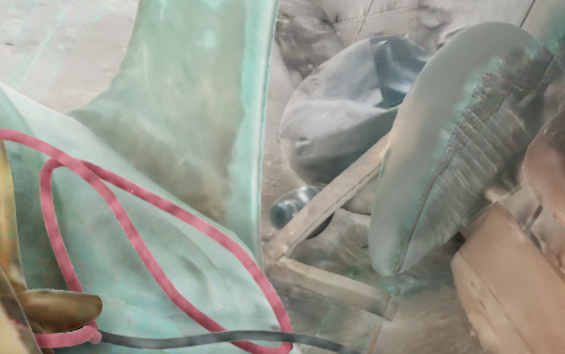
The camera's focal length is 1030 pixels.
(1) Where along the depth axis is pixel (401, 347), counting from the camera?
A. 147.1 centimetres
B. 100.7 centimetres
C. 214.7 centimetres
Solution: B
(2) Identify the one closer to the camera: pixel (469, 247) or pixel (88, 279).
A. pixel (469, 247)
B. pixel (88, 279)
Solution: B
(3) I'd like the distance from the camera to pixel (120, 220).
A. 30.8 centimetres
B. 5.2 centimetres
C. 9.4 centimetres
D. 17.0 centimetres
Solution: A
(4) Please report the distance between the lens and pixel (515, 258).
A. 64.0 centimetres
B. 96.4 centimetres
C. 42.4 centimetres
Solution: B
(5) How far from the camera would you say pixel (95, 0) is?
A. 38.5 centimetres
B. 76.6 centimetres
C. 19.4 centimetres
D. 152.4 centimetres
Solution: D
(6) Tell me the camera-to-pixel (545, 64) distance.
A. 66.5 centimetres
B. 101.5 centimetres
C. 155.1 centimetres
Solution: B
